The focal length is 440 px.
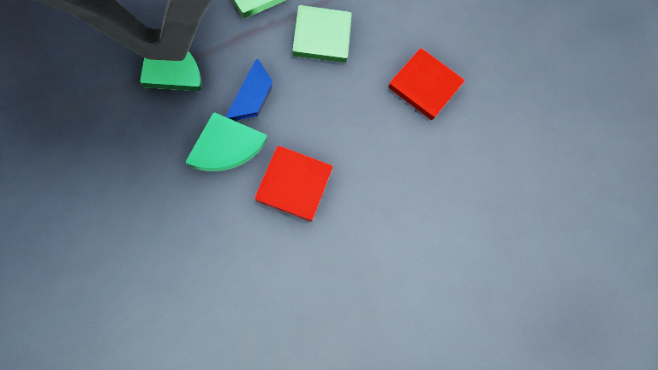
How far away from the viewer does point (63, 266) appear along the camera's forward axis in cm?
16.5

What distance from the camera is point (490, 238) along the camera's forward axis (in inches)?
7.22

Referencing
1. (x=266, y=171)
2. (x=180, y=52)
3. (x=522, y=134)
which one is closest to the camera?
(x=180, y=52)

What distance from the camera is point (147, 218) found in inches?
6.82

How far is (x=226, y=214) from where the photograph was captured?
17.7 cm

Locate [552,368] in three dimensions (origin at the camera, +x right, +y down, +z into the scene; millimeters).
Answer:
(86, 71, 170)

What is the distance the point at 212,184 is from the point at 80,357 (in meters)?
0.077

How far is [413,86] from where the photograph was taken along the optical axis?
0.643ft

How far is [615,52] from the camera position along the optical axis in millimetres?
217

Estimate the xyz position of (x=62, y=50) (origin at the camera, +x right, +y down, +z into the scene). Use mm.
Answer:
(-115, -58, 191)

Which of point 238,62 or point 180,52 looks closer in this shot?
point 180,52

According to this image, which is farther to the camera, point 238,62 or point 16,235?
point 238,62

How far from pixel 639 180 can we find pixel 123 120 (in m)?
0.226

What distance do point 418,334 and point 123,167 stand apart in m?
0.134

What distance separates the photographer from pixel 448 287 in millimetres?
176

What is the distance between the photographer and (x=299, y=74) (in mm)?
198

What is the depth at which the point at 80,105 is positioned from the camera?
185 mm

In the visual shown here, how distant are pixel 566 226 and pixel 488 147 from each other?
0.046m

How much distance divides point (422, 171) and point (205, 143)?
0.092 metres

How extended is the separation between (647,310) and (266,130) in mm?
173

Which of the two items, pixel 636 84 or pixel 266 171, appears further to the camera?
pixel 636 84

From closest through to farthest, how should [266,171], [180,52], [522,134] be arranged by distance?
[180,52], [266,171], [522,134]

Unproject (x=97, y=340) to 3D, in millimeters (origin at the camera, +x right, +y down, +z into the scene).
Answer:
(-83, 56, 159)
